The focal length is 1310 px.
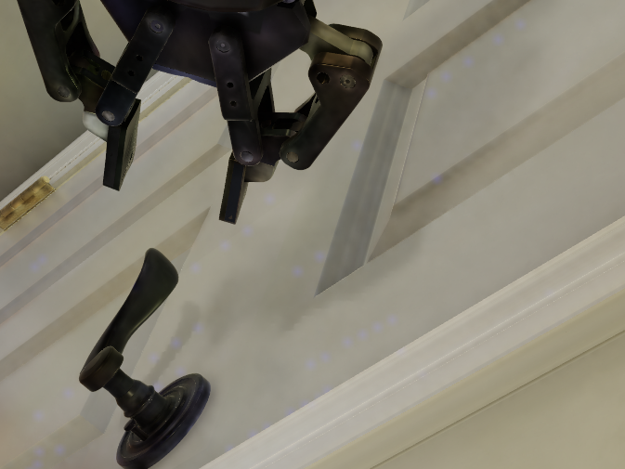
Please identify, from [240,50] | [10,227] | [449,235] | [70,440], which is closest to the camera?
[240,50]

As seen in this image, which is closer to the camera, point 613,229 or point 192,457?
point 613,229

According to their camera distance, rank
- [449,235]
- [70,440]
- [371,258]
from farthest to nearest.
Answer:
[70,440] → [371,258] → [449,235]

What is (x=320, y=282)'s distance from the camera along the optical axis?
27.72 inches

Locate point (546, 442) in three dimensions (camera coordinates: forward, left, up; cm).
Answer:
(44.1, -8.0, -7.1)

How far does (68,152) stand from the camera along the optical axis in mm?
1605

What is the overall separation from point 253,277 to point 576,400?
1.212ft

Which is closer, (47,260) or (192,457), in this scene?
(192,457)

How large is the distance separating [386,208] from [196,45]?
0.836 feet

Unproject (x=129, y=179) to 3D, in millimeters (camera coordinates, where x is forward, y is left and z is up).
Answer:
(1290, 178, 53)

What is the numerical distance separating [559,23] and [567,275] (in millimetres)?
272

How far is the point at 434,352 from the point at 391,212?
0.189 meters

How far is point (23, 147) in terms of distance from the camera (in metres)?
1.650

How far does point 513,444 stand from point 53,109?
1238mm

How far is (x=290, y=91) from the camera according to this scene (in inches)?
42.26

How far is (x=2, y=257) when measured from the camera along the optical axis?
150.6 cm

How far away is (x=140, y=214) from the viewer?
1170mm

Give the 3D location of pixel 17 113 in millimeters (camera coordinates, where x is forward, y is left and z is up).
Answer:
(1624, 360, 147)

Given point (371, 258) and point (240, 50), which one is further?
point (371, 258)

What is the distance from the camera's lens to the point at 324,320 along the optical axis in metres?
0.660

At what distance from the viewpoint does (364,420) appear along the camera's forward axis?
51.5 centimetres

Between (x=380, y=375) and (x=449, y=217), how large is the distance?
0.123 m

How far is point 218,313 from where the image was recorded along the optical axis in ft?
2.588
